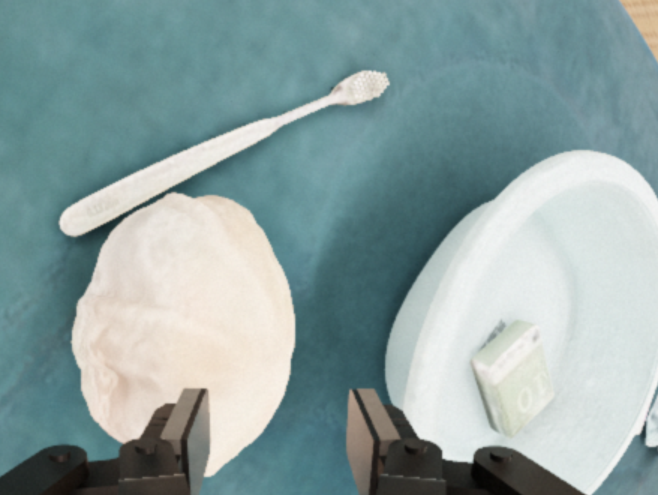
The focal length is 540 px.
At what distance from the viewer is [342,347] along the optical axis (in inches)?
12.43

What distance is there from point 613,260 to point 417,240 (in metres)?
0.17

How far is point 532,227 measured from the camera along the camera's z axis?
37.4 centimetres

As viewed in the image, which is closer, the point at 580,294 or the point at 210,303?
the point at 210,303

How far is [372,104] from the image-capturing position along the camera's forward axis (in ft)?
0.99

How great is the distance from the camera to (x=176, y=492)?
0.261ft

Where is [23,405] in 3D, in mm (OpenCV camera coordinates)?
(-155, 78, 231)

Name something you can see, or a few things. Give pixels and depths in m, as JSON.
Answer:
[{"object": "white toothbrush", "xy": [120, 191], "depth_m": 0.235}]

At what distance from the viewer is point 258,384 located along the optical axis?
0.674ft

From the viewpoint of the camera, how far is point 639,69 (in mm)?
428

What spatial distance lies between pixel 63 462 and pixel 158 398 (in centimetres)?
8.5

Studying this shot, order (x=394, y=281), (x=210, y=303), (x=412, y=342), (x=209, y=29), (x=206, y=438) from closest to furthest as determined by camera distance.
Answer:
(x=206, y=438) < (x=210, y=303) < (x=209, y=29) < (x=412, y=342) < (x=394, y=281)

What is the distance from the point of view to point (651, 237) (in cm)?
33.0

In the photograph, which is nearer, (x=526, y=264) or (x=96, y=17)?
(x=96, y=17)

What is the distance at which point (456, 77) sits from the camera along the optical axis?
1.071 feet

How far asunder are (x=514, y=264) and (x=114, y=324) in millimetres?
284

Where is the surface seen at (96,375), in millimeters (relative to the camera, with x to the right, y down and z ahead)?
(-90, 49, 190)
